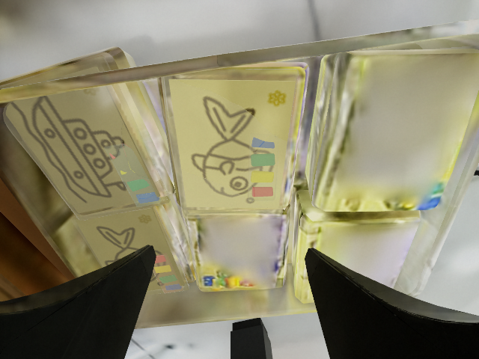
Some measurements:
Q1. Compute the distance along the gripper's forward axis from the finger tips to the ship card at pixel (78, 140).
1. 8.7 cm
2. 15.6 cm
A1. 1.

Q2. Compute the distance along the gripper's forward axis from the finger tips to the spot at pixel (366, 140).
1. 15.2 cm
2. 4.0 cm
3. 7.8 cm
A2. 3.

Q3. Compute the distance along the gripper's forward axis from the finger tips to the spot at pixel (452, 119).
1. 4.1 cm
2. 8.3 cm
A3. 2.

